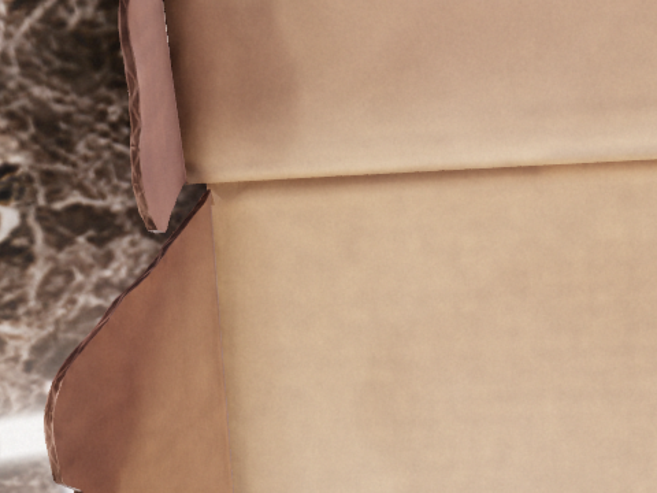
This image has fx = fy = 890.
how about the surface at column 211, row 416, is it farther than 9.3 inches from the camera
no
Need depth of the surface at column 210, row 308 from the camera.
Looks like 5.6 inches.
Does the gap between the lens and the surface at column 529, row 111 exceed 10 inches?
no
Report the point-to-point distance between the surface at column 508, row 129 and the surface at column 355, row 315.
approx 1.6 inches
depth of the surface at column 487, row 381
Close to 6.0 inches.
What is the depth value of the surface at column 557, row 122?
The depth is 5.6 inches.
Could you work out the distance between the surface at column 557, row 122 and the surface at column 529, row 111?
I'd say 0.2 inches.
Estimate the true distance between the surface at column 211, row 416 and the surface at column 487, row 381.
Roughly 1.9 inches in a straight line.
